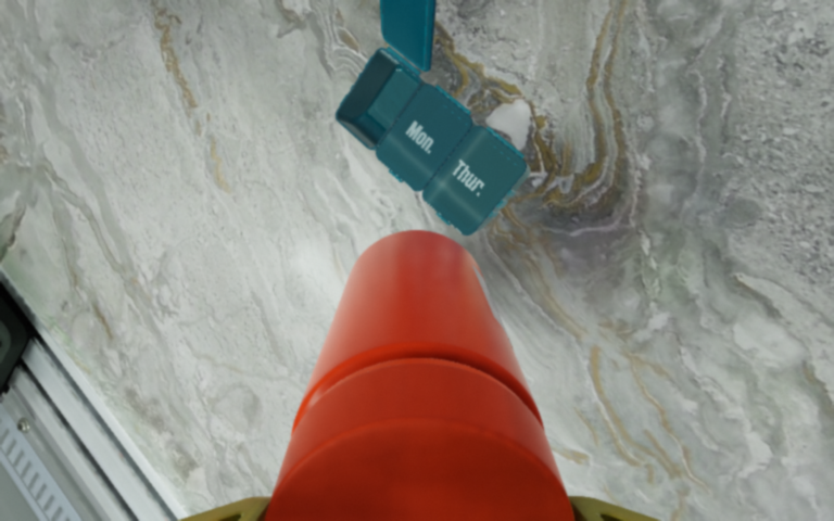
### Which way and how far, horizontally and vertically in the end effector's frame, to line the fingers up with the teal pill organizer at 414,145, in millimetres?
2 mm left, 60 mm up

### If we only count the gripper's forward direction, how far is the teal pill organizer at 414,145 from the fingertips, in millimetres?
136 mm

